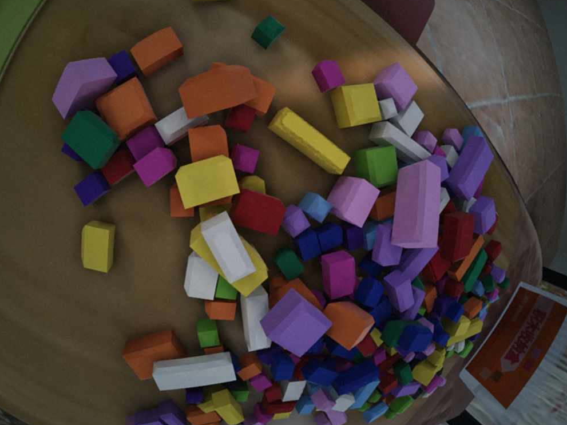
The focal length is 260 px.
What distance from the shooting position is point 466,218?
113 mm

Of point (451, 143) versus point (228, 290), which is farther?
point (451, 143)

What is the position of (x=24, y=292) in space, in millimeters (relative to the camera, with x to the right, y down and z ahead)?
(-115, 36, 73)

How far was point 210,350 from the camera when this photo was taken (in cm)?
9.5

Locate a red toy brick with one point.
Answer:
(458, 225)

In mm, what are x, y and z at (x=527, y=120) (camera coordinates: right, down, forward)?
(1428, -535, 1002)

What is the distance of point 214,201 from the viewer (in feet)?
0.259

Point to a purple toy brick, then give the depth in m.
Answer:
(467,172), 0.111 m

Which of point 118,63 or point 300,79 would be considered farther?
point 300,79

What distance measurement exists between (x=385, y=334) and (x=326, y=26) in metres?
0.142

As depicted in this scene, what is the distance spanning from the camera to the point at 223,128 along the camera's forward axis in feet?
0.299

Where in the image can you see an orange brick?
[146,349]

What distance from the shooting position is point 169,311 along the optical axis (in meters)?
0.097

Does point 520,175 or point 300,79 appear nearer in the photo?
point 300,79

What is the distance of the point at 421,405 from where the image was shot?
194 mm

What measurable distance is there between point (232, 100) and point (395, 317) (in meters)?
0.120

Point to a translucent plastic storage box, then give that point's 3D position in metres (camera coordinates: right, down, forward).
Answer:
(499, 385), at (0.255, 0.203, 0.188)

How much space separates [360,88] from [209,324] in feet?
0.367

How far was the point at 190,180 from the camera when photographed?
0.068 meters

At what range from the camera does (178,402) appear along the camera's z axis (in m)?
0.107

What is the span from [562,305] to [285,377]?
0.355m
